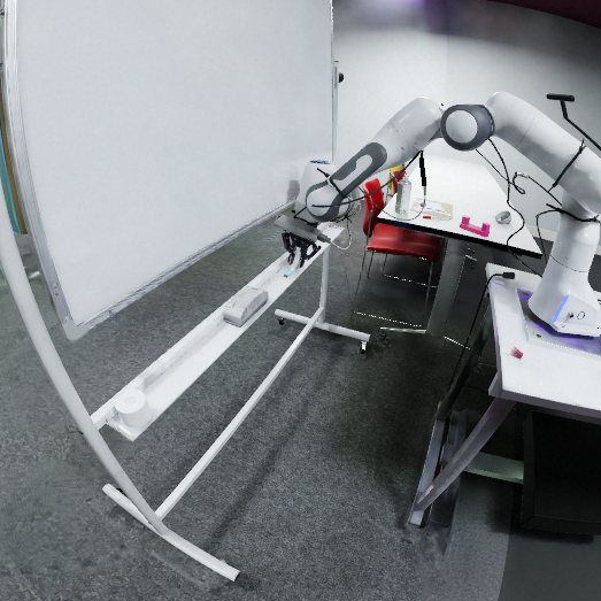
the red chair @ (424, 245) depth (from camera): 1889 mm
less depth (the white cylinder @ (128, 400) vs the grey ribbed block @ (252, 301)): The white cylinder
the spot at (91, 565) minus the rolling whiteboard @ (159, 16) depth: 325 mm
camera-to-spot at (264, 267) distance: 2572 mm
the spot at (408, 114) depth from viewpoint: 656 mm
